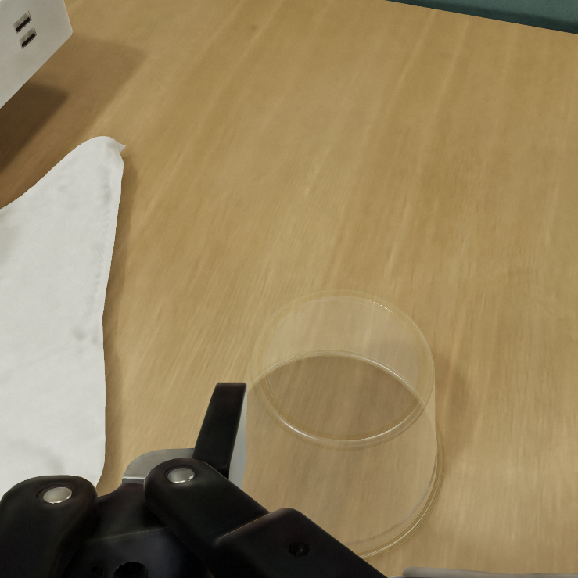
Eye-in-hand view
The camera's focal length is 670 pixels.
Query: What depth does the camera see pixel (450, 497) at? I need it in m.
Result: 0.259 m
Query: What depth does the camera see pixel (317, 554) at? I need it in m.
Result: 0.086 m
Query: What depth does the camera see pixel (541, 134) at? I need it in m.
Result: 0.386 m
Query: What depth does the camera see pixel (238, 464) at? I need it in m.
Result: 0.137 m
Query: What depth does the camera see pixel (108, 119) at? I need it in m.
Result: 0.392 m
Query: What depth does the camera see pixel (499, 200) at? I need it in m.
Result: 0.354 m
